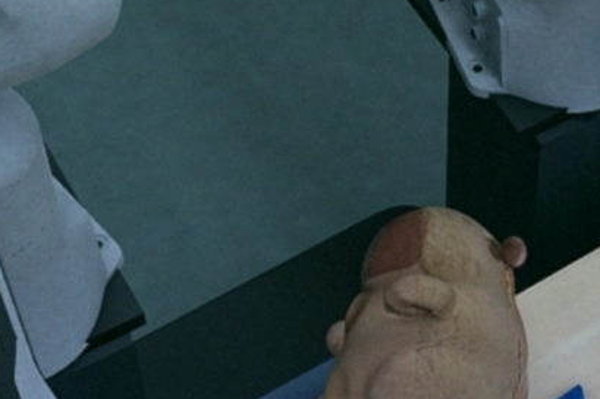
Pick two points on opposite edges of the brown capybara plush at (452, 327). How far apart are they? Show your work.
Actual size ≈ 14.1 cm
Edge pixels: (330, 327), (523, 327)
Apparent size = 523 - 330 = 193 px
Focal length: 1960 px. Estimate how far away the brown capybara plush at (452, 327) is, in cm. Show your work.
Distance from the camera = focal length × actual size / apparent size = 1960 × 14.1 / 193 = 143.2 cm
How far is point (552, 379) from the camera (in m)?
1.431
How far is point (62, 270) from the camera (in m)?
1.399
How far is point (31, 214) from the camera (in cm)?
132.4
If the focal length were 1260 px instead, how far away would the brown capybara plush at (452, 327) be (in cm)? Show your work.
Distance from the camera = focal length × actual size / apparent size = 1260 × 14.1 / 193 = 92.1 cm
